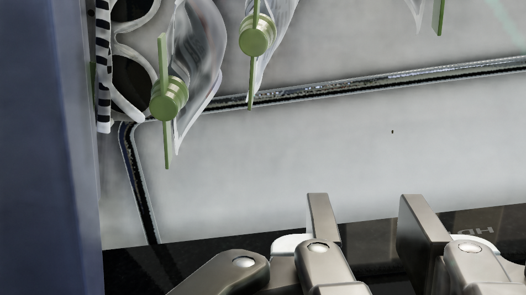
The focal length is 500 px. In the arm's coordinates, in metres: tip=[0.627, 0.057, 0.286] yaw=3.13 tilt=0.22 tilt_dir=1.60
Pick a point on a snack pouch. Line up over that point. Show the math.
Snack pouch: at (269, 16)
Where the gripper would land: (318, 36)
Error right in the picture ≈ -0.032 m
Error up in the picture ≈ 0.042 m
Picture right, in the arm's axes = (cos(yaw), sin(yaw)) = (cos(3.13), sin(3.13)) = (-1.000, 0.012)
Picture up, in the arm's axes = (-sin(yaw), cos(yaw)) = (-0.012, -1.000)
Move = error right × picture right + error up × picture up = -0.032 × (-1.000, 0.012) + 0.042 × (-0.012, -1.000) = (0.031, -0.042) m
Target = tip + move = (0.627, 0.057) + (0.031, -0.042) = (0.658, 0.015) m
Length of the move = √(0.031² + (-0.042)²) = 0.052 m
Already lined up (within 0.02 m)? 0.052 ≥ 0.02, so no
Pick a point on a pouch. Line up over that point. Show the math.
Pouch: at (196, 80)
Where the gripper would land: (318, 36)
Error right in the picture ≈ -0.073 m
Error up in the picture ≈ 0.000 m
Picture right, in the arm's axes = (cos(yaw), sin(yaw)) = (cos(3.13), sin(3.13)) = (-1.000, 0.012)
Picture up, in the arm's axes = (-sin(yaw), cos(yaw)) = (-0.012, -1.000)
Move = error right × picture right + error up × picture up = -0.073 × (-1.000, 0.012) + 0.000 × (-0.012, -1.000) = (0.073, -0.001) m
Target = tip + move = (0.627, 0.057) + (0.073, -0.001) = (0.700, 0.056) m
Length of the move = √(0.073² + (-0.001)²) = 0.073 m
Already lined up (within 0.02 m)? 0.073 ≥ 0.02, so no
